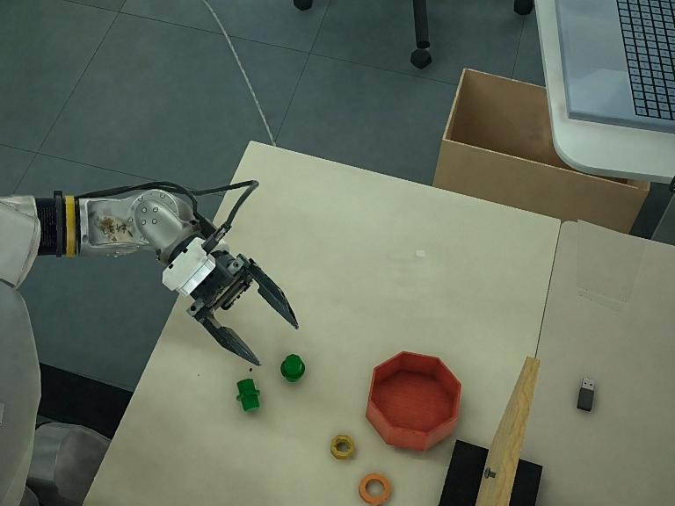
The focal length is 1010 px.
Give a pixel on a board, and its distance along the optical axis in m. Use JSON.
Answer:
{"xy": [473, 480], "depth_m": 1.002}

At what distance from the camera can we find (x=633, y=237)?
1222 mm

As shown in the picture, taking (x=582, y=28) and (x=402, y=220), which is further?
(x=582, y=28)

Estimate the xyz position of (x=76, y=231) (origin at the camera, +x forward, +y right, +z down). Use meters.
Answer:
(1.002, -0.258, -0.021)

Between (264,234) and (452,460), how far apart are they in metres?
0.35

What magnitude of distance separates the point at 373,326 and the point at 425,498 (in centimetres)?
20.7

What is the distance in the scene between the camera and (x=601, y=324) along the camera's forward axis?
1145 millimetres

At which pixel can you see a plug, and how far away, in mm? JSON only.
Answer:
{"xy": [249, 397], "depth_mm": 1041}

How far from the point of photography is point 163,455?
102.0cm

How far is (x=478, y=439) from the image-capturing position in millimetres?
1051

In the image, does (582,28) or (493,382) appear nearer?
(493,382)

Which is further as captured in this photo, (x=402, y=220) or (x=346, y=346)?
(x=402, y=220)

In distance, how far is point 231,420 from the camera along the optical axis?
104.7 centimetres

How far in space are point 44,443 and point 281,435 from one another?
10.40 inches

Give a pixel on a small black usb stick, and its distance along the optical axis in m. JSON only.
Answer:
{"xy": [585, 402], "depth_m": 1.075}

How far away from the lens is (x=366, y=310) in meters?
1.14

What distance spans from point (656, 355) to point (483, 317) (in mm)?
195

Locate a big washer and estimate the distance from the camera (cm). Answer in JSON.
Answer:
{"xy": [364, 495], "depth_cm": 100.0}

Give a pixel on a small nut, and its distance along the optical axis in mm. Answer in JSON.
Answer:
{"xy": [341, 437], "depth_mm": 1032}

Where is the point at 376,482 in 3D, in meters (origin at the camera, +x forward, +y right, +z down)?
(1.016, 0.039, 0.231)

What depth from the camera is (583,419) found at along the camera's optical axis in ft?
3.52

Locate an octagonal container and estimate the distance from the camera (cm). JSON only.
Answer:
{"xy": [411, 391], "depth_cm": 107.5}

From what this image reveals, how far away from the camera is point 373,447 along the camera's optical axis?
3.407 feet
